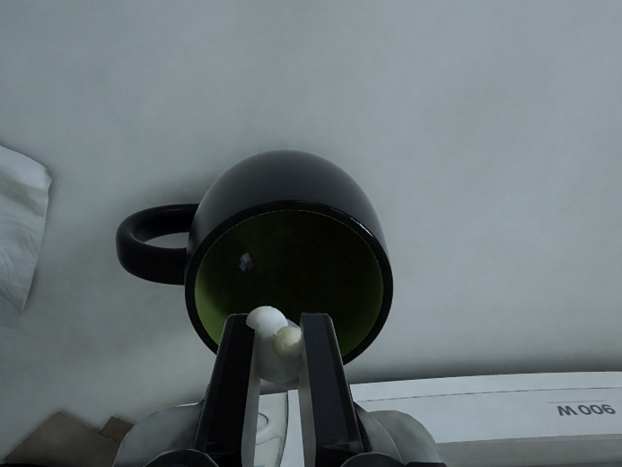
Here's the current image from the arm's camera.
Measure the sideways offset of the brown cardboard seen at column 60, row 433 from the jaws. Give it in centimetres. No need to be exact. 21 left
Is the fingertip distance to the black mug seen at column 285, row 251 shorter than 40 cm? Return a boolean. True
How far forward is the brown cardboard seen at column 60, row 433, measured from the fingertips along where the gripper points, in centimetres? No need to be exact. 17
